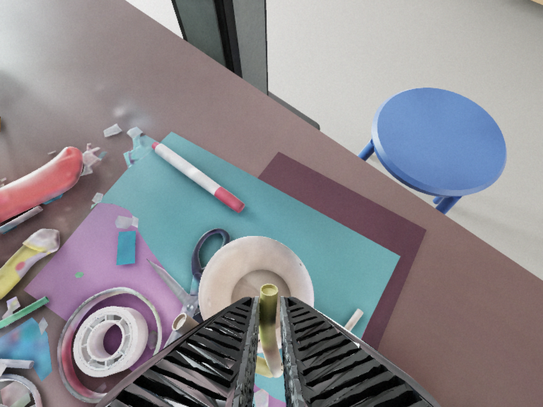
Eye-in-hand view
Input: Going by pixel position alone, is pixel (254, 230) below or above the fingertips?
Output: above
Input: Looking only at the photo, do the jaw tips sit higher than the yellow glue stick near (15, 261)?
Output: no
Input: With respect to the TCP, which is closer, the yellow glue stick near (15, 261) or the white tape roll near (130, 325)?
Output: the white tape roll
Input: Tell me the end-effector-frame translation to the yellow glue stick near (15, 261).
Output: left 9.5 inches, then down 2.8 inches, then forward 5.8 inches
